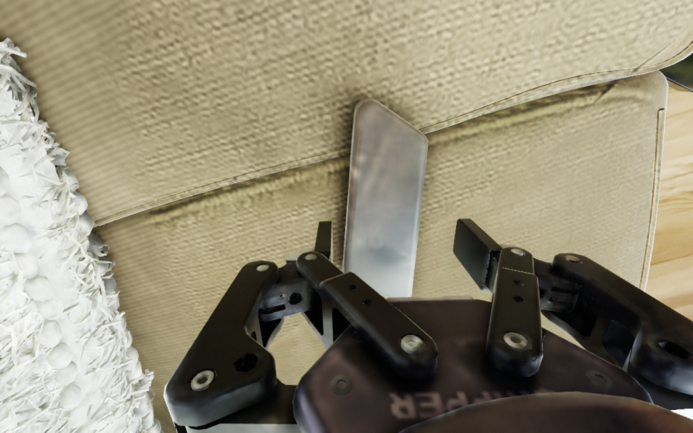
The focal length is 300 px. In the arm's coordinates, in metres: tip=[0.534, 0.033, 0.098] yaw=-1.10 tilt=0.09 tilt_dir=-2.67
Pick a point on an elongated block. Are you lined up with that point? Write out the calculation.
Elongated block: pixel (383, 239)
Spot straight below the gripper: (388, 219)
Gap right in the image ~ -0.002 m
Gap up in the image ~ -0.013 m
Image right, in the arm's axes = (cos(yaw), sin(yaw)) = (cos(-1.10), sin(-1.10)) = (0.454, -0.891)
Image up, in the arm's axes = (-sin(yaw), cos(yaw)) = (0.891, 0.454)
Move = gap right * image right + gap up * image up = -0.002 * (0.454, -0.891) + (-0.013) * (0.891, 0.454) = (-0.012, -0.004) m
Goal = tip + move = (0.534, 0.033) + (-0.012, -0.004) = (0.522, 0.029) m
Distance to move = sqrt((-0.012)**2 + (-0.004)**2) = 0.013 m
Lined up (within 0.02 m)? 0.013 < 0.02, so yes
